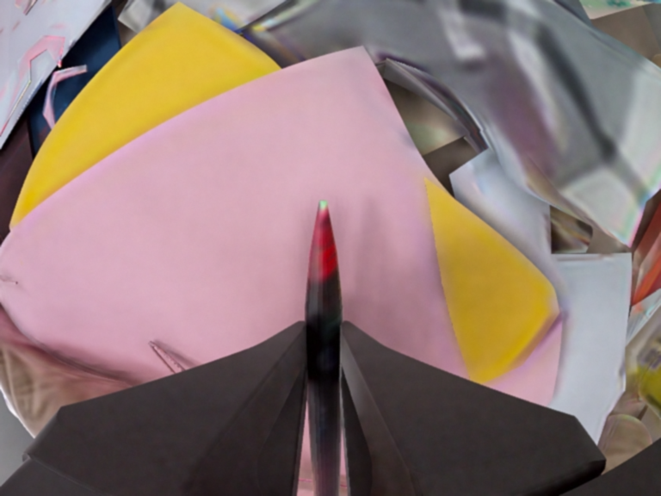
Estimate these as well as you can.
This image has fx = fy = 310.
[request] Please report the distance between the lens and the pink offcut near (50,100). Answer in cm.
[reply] about 8.8 centimeters
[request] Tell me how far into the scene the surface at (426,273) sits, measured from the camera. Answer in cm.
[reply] about 11.0 centimeters
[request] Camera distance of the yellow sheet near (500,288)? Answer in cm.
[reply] about 11.0 centimeters
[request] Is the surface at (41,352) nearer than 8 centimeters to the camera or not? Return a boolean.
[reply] false
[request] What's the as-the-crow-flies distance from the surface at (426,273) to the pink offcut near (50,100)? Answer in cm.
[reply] about 18.2 centimeters
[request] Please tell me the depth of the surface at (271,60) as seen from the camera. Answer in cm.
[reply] about 8.0 centimeters
